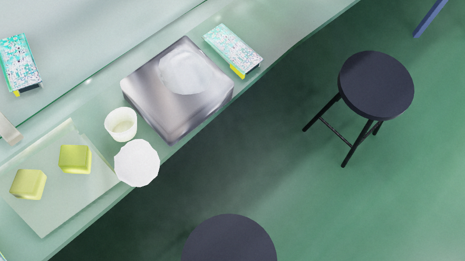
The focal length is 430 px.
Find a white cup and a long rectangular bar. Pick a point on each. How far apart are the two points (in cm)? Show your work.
White cup: pixel (119, 120), depth ≈ 102.6 cm
Long rectangular bar: pixel (0, 125), depth ≈ 96.8 cm
Difference across the image ≈ 25.0 cm
Depth difference = 102.6 - 96.8 = 5.8 cm
Distance = sqrt(difference across the image^2 + depth difference^2) = sqrt(25.0^2 + 5.8^2) = 25.7 cm
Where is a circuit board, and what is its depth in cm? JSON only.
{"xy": [11, 53], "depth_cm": 105.5}
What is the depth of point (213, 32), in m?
1.16
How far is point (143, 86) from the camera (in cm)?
99.4
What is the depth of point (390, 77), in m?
1.64
